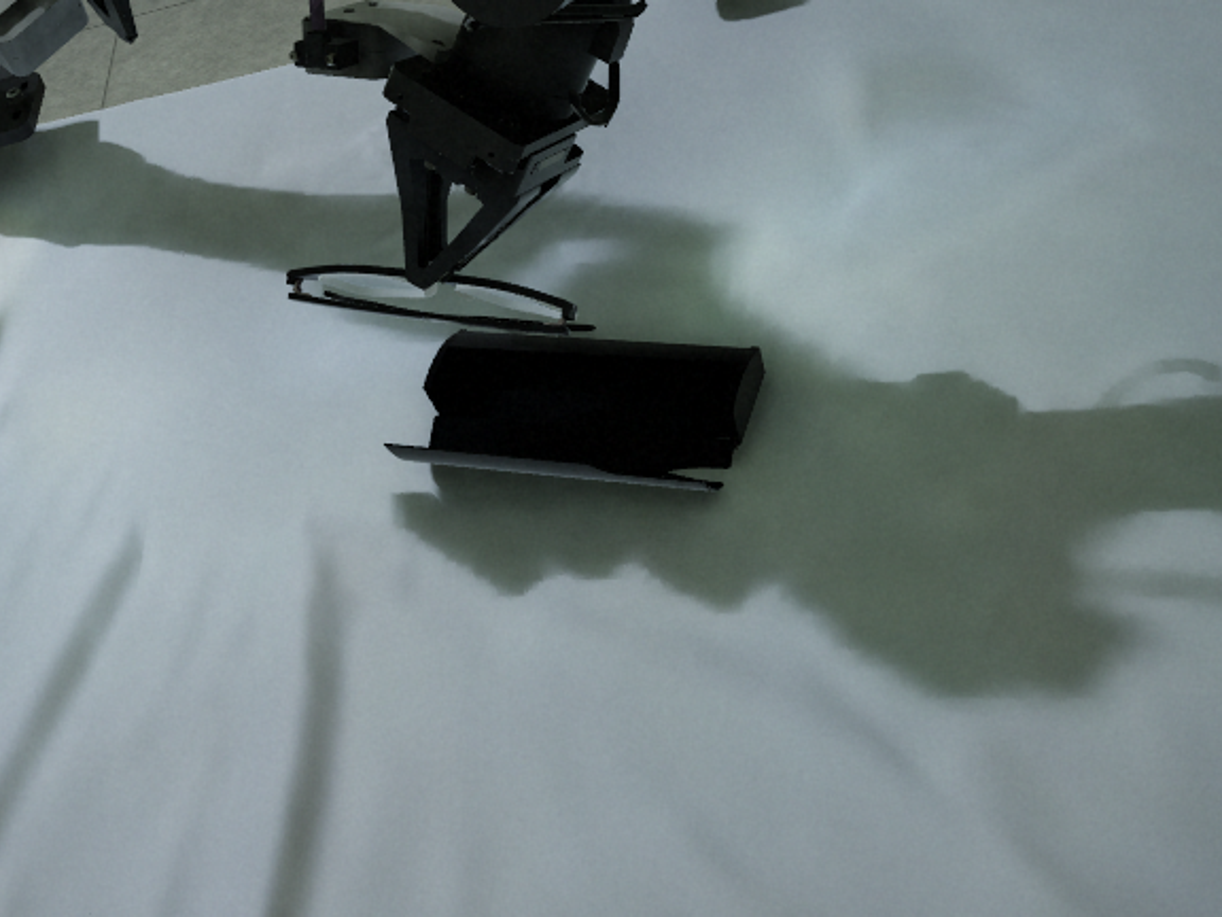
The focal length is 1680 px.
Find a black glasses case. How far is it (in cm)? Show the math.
Location: (669, 404)
Opposite edges: (424, 388), (748, 420)
Size in pixels = √((748 - 424)² + (420 - 388)²) = 326 px
Real size ≈ 16.6 cm
Distance from the camera = focal length · real size / size in pixels = 1680 · 16.6 / 326 = 85.5 cm
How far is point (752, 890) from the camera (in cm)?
63.5
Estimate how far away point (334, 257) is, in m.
0.991
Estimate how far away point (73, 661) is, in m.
0.808
